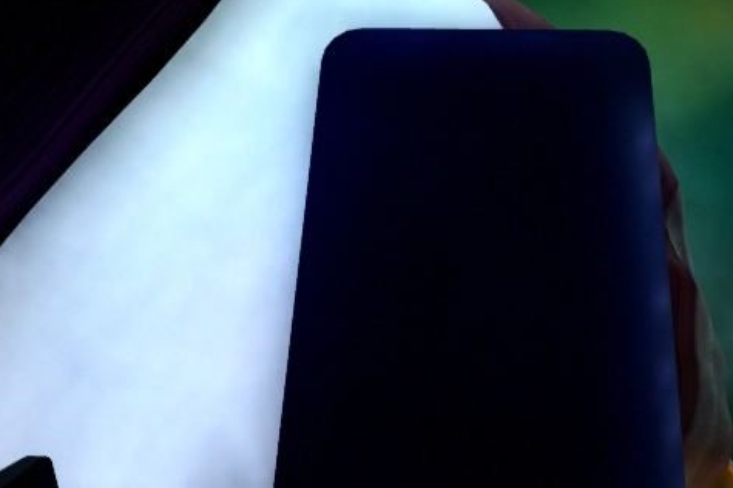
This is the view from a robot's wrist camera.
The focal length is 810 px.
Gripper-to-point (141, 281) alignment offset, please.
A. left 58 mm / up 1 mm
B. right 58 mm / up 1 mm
A
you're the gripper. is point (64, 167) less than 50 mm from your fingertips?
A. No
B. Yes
A
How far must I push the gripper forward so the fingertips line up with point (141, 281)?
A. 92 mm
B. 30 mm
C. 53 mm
C
